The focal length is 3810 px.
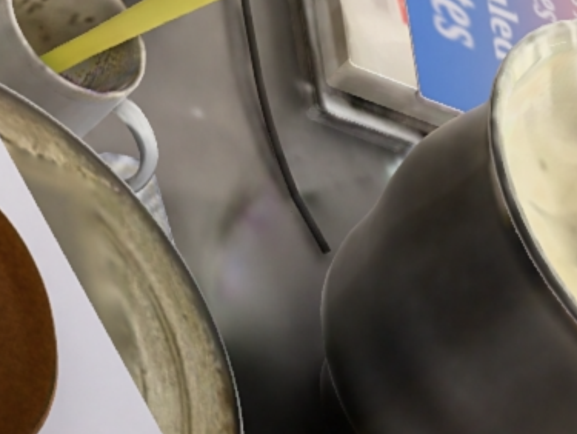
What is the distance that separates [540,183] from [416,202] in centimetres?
14.6

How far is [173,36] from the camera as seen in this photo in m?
1.987

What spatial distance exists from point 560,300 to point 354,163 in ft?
1.070

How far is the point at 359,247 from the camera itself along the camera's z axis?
1842 mm

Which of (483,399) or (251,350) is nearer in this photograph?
(483,399)

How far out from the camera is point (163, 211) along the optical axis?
6.238 ft

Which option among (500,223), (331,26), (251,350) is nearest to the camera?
(500,223)

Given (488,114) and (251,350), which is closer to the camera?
(488,114)

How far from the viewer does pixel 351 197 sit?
6.586ft

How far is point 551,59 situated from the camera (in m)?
1.836

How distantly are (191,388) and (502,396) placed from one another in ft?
0.545

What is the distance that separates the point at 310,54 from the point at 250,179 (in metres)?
0.103

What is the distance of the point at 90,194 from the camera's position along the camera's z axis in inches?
67.06

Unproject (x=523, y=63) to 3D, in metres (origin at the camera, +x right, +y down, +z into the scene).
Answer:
(0.111, -0.072, 1.803)

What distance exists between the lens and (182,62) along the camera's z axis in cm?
198.0

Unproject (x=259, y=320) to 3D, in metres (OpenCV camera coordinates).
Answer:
(-0.015, 0.052, 1.908)

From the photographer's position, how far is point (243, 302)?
1908 mm
